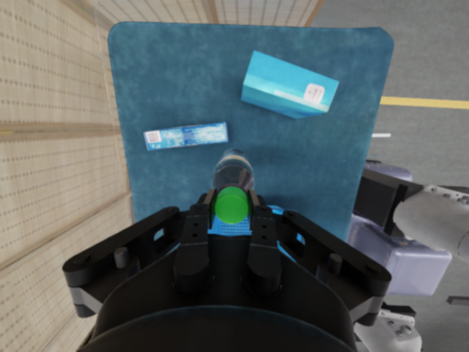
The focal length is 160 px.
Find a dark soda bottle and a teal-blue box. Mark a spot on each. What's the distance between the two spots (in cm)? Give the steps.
Dark soda bottle: at (231, 166), depth ≈ 19.7 cm
Teal-blue box: at (263, 75), depth ≈ 27.1 cm
Gap in the image plane ≈ 16.6 cm
Depth gap = 27.1 - 19.7 = 7.4 cm
Total distance = √(gap in the image plane² + depth gap²) = √(16.6² + 7.4²) = 18.2 cm
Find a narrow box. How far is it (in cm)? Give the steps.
Position in the image: (220, 133)
Edges: (145, 140), (227, 131)
Size in pixels = √((227 - 145)² + (140 - 131)²) = 82 px
Actual size ≈ 21.6 cm
Distance = focal length · actual size / size in pixels = 160 · 21.6 / 82 = 42.1 cm
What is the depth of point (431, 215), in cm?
42.2
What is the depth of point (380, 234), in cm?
60.7
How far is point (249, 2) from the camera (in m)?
0.66
